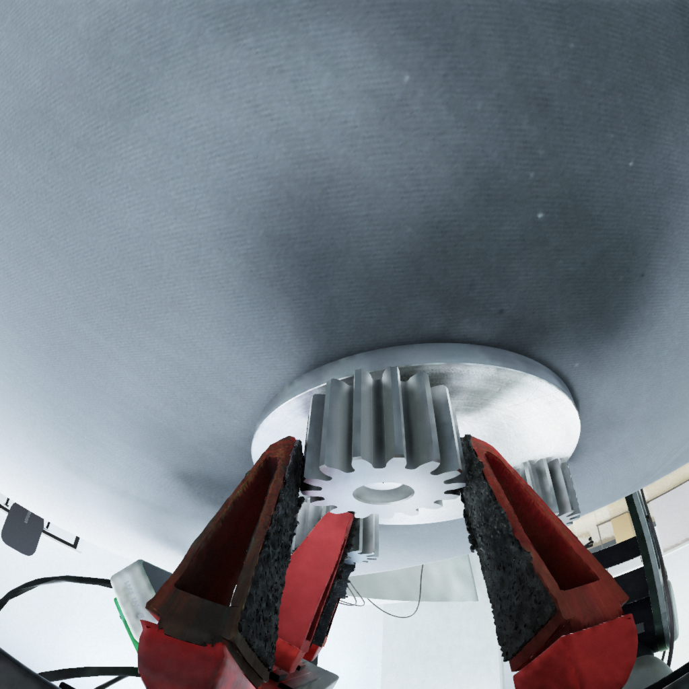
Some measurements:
Operator: Any idea how far the spot at (225, 161) is from the spot at (107, 175) (centimetres)?
Robot: 3.2cm
Operator: the camera and the spot at (46, 340) more than 30cm apart?
Robot: No
Operator: What distance is the spot at (630, 299) from the camera at (centimetres)?
Robot: 8.1cm
